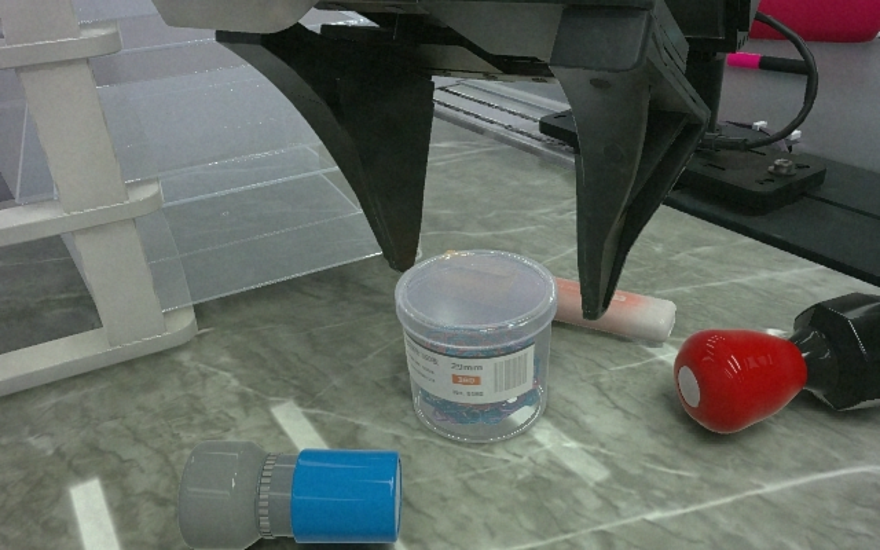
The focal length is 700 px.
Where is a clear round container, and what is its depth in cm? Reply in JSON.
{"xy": [476, 407], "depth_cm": 25.0}
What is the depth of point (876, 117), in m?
0.553
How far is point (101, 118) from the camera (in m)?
0.274
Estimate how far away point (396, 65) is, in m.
0.268
